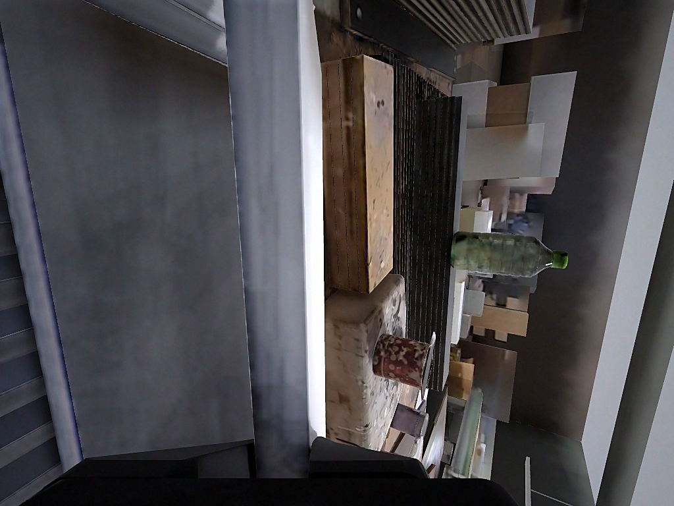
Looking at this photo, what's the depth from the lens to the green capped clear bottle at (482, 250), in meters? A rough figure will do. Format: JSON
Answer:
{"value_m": 0.62}
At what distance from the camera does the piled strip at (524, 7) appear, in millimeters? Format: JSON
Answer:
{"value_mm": 676}
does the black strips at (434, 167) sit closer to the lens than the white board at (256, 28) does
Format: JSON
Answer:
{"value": false}
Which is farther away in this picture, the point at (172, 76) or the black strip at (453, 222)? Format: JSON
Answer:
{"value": "black strip at (453, 222)"}
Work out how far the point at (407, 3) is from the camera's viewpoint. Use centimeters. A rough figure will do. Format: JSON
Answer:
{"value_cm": 62}
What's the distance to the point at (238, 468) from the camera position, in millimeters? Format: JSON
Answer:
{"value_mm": 77}
